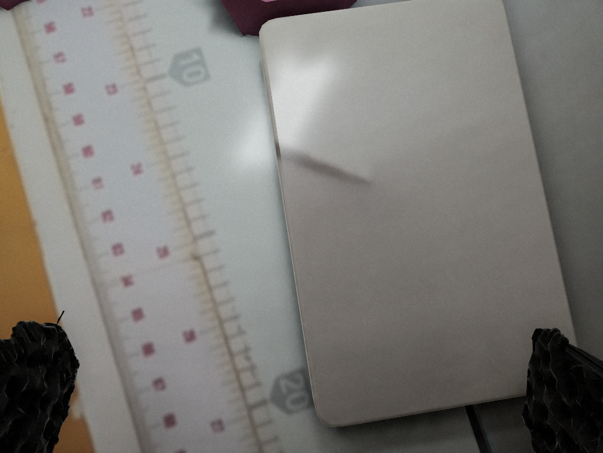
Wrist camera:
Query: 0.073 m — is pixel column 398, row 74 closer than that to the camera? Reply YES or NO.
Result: NO.
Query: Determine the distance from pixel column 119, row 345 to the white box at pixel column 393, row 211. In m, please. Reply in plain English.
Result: The 3D distance between pixel column 119, row 345 and the white box at pixel column 393, row 211 comes to 0.084 m.
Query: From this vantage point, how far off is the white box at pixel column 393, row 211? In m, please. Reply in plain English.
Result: The white box at pixel column 393, row 211 appears at a camera distance of 0.134 m.
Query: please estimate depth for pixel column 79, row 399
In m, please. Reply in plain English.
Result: From where the picture was taken, pixel column 79, row 399 is about 0.139 m away.
